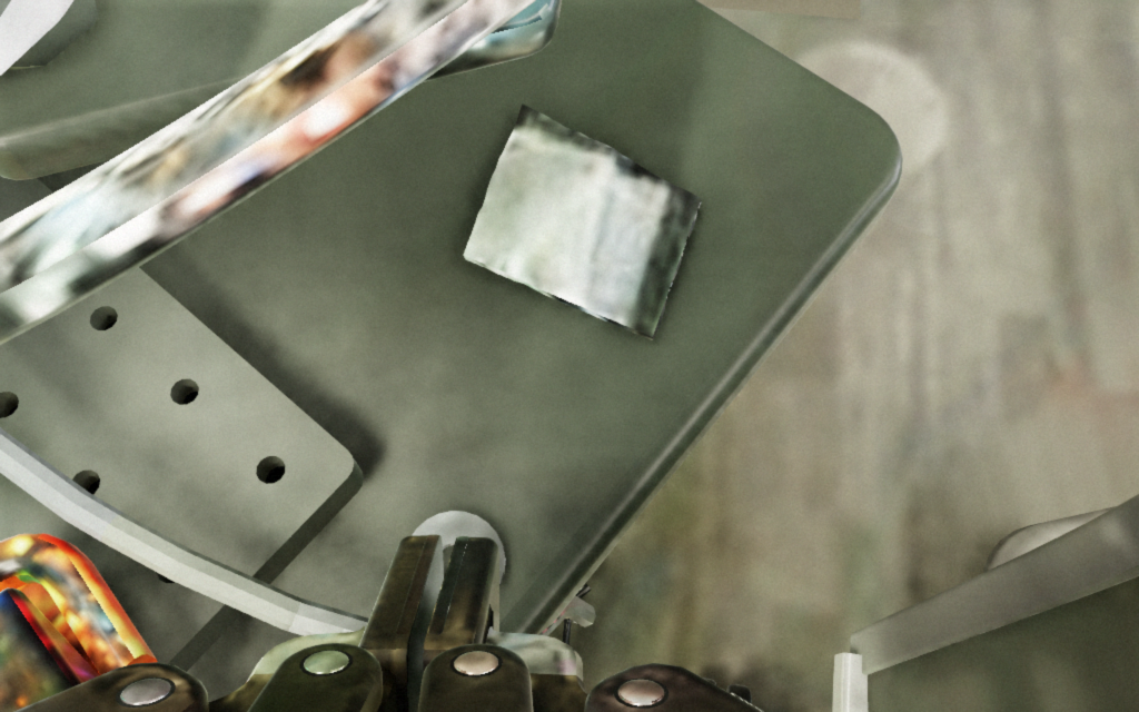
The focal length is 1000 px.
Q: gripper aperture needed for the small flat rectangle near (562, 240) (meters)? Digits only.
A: 0.047
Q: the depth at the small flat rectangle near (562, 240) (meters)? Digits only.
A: 0.225
